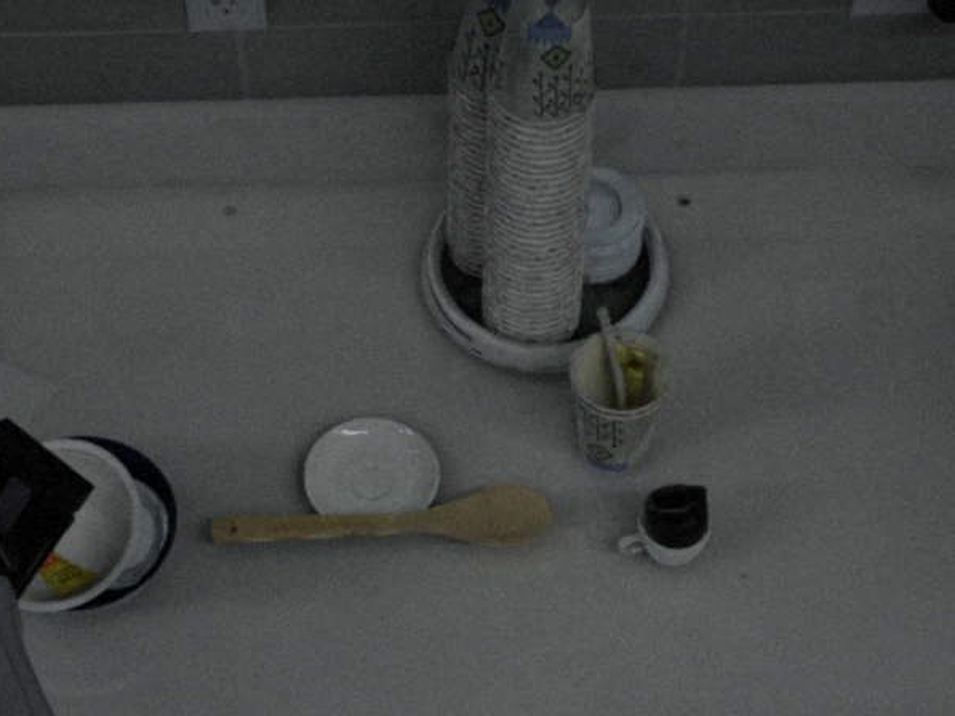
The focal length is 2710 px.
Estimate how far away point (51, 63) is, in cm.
249.7
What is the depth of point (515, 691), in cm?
231.8
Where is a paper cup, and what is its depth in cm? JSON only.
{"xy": [627, 433], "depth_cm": 236.0}
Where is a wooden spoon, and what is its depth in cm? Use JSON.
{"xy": [471, 523], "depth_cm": 237.8}
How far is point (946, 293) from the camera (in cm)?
252.4
